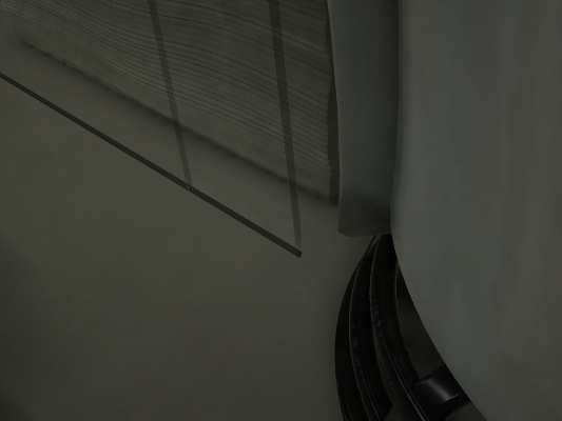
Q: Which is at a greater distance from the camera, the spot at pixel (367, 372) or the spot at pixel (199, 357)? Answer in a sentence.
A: The spot at pixel (199, 357) is further away.
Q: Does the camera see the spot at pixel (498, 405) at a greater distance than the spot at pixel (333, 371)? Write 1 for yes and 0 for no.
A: 0
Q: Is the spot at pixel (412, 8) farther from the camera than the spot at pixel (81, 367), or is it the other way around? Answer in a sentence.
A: I'd go with the spot at pixel (81, 367).
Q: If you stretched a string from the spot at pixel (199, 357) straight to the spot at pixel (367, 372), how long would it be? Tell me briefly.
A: 5.4cm or so.
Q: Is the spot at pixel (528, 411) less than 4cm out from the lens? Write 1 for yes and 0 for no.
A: 0
